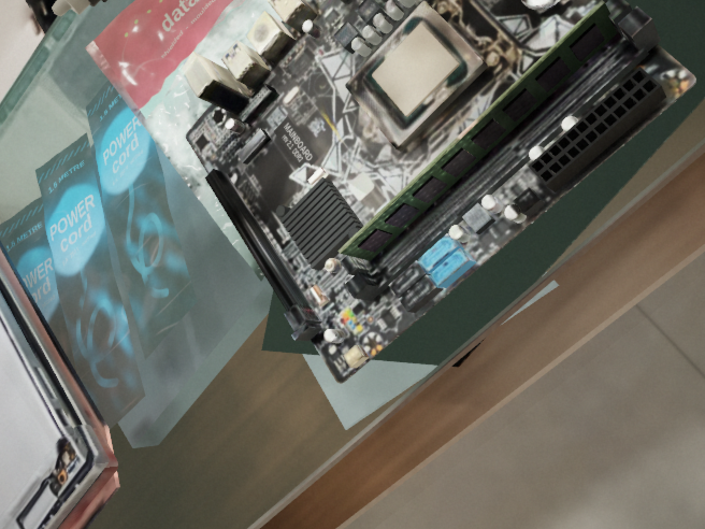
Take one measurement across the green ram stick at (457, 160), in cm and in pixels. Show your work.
Actual span ≈ 13.0 cm
Edge pixels: (355, 257), (608, 17)
Apparent span = sqrt((608 - 355)^2 + (257 - 17)^2) = 349 px
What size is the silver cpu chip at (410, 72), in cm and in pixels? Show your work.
Actual span ≈ 3.0 cm
Edge pixels: (388, 95), (440, 43)
Apparent span = sqrt((440 - 388)^2 + (95 - 43)^2) = 74 px
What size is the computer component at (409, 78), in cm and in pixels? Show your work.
Actual span ≈ 5.1 cm
Edge pixels: (369, 118), (456, 33)
Apparent span = sqrt((456 - 369)^2 + (118 - 33)^2) = 122 px
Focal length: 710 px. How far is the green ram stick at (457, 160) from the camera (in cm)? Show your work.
Depth = focal length * actual span / apparent span = 710 * 13.0 / 349 = 26.4 cm
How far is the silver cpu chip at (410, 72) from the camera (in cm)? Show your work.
Depth = focal length * actual span / apparent span = 710 * 3.0 / 74 = 28.8 cm
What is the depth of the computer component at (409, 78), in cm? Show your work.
Depth = focal length * actual span / apparent span = 710 * 5.1 / 122 = 29.7 cm
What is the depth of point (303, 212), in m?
0.333
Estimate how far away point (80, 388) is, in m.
0.421
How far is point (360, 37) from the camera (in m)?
0.331
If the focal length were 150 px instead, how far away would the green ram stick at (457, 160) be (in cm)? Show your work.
Depth = focal length * actual span / apparent span = 150 * 13.0 / 349 = 5.6 cm
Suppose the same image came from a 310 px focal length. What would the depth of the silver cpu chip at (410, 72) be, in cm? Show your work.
Depth = focal length * actual span / apparent span = 310 * 3.0 / 74 = 12.6 cm
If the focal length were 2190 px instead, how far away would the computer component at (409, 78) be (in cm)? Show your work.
Depth = focal length * actual span / apparent span = 2190 * 5.1 / 122 = 91.5 cm
